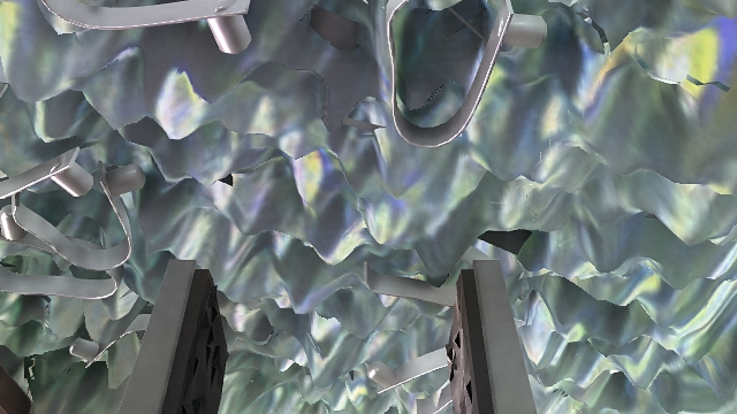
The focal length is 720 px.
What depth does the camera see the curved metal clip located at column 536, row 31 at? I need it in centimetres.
About 13.2 cm
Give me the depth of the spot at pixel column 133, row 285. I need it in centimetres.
About 19.9 cm
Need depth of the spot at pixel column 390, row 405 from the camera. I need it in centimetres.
About 26.7 cm
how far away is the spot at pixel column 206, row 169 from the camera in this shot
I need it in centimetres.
About 16.8 cm
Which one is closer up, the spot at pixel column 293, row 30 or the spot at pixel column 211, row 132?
The spot at pixel column 293, row 30
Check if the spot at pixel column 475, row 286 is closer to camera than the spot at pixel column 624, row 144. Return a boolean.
True
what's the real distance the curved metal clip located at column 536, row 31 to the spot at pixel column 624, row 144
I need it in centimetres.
About 3.0 cm
